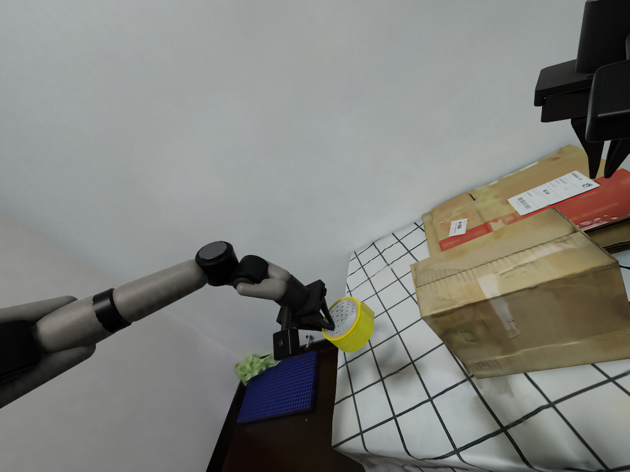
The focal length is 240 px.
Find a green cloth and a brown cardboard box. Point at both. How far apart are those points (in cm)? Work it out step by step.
Green cloth: at (255, 369), depth ≈ 159.9 cm
Brown cardboard box: at (557, 291), depth ≈ 27.4 cm
Offset across the image ≈ 106.4 cm
Depth offset = 159.9 − 27.4 = 132.5 cm
Distance = √(offset across the image² + depth offset²) = √(106.4² + 132.5²) = 169.9 cm
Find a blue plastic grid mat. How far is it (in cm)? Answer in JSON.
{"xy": [297, 383], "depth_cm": 134.9}
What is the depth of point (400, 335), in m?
0.56
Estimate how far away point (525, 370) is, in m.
0.37
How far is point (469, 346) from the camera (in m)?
0.36
